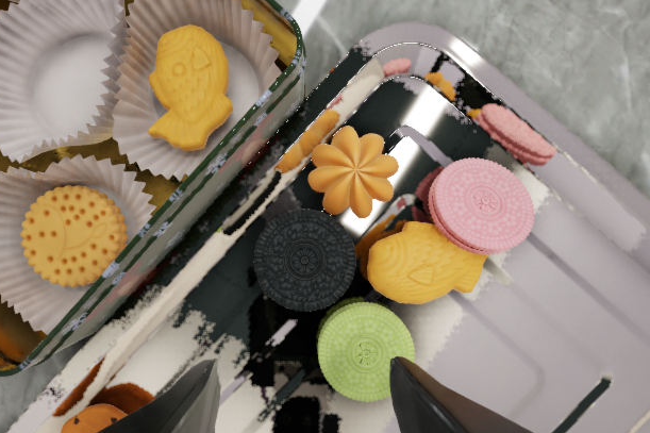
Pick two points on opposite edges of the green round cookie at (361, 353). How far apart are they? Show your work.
Real size ≈ 4.4 cm
Opposite edges: (336, 390), (390, 311)
Size in the image = sqrt((390 - 336)^2 + (390 - 311)^2) = 96 px
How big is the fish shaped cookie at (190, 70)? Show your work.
Real size ≈ 5.7 cm
Opposite edges: (190, 24), (190, 150)
Size in the image = 150 - 24 = 126 px
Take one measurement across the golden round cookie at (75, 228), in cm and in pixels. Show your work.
Real size ≈ 4.8 cm
Opposite edges: (36, 273), (105, 194)
Size in the image = sqrt((105 - 36)^2 + (273 - 194)^2) = 105 px
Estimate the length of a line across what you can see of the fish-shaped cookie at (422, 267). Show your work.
Real size ≈ 4.5 cm
Opposite edges: (376, 242), (468, 292)
Size in the image = sqrt((468 - 376)^2 + (292 - 242)^2) = 105 px
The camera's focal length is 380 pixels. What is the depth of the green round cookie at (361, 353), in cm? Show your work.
Depth = focal length * real size / size in the image = 380 * 4.4 / 96 = 17.4 cm
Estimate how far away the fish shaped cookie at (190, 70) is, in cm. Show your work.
Depth = focal length * real size / size in the image = 380 * 5.7 / 126 = 17.2 cm
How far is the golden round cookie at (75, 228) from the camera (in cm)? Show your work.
Depth = focal length * real size / size in the image = 380 * 4.8 / 105 = 17.4 cm
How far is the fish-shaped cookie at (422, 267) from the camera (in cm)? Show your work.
Depth = focal length * real size / size in the image = 380 * 4.5 / 105 = 16.3 cm
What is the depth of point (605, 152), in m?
0.181
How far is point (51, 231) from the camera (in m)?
0.178
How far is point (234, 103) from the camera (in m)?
0.187
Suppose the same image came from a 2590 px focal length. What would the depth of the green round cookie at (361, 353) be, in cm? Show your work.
Depth = focal length * real size / size in the image = 2590 * 4.4 / 96 = 118.7 cm
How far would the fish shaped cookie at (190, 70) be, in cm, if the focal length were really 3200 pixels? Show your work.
Depth = focal length * real size / size in the image = 3200 * 5.7 / 126 = 144.8 cm
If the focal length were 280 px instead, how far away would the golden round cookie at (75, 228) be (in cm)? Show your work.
Depth = focal length * real size / size in the image = 280 * 4.8 / 105 = 12.8 cm
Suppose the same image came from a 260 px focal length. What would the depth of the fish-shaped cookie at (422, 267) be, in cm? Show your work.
Depth = focal length * real size / size in the image = 260 * 4.5 / 105 = 11.1 cm
